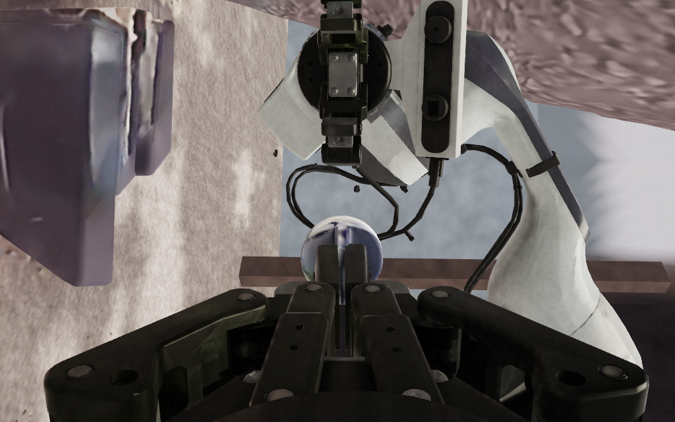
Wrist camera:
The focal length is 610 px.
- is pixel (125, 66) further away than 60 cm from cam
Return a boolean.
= True
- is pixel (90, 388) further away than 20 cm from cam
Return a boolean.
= False
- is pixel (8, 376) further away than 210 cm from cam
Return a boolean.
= False
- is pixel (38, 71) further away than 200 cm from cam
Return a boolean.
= False
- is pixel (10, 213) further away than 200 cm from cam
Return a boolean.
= False
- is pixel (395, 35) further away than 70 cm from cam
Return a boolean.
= True
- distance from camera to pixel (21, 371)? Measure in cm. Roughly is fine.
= 142
